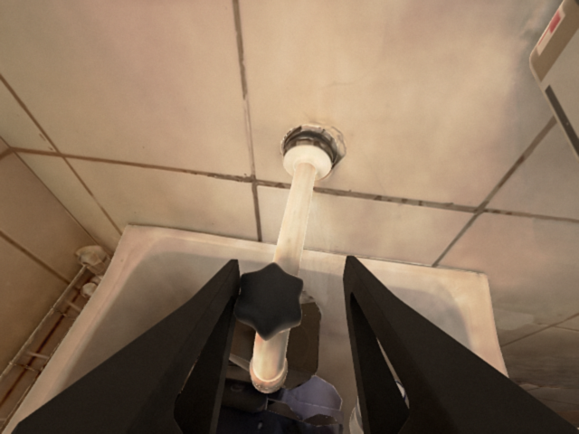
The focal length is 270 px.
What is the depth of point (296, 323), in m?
0.105
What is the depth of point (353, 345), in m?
0.099
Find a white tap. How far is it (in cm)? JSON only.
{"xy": [310, 149], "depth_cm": 21.1}
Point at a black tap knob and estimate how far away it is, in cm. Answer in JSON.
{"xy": [280, 294], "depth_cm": 10.4}
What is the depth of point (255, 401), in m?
0.386
